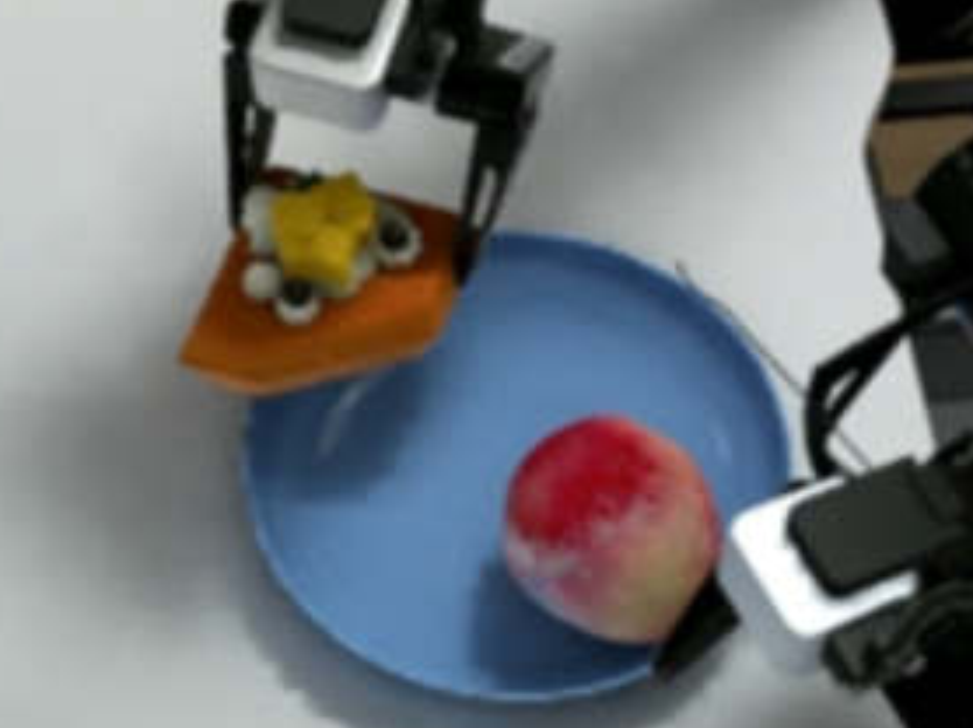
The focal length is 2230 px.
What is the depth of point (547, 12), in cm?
95.6
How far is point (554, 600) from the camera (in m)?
0.758
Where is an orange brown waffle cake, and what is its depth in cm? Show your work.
Location: (344, 306)
Endpoints: (226, 252), (429, 339)
Apparent size = √((429 − 226)² + (339 − 252)²) = 221 px
Real size ≈ 7.8 cm
Distance = focal length × real size / apparent size = 2230 × 7.8 / 221 = 78.7 cm
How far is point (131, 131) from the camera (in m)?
0.911
